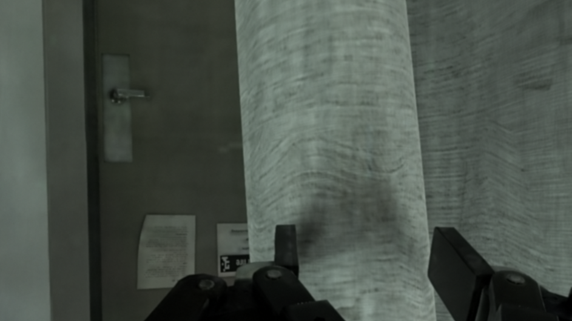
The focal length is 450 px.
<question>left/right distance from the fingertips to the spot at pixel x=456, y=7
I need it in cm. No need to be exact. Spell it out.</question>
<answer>right by eight centimetres</answer>
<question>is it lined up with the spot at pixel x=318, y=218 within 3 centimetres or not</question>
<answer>yes</answer>
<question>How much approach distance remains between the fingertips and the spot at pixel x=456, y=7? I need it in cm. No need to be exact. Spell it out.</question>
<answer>sixteen centimetres</answer>
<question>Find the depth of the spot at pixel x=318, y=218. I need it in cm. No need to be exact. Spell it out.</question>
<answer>seventeen centimetres</answer>
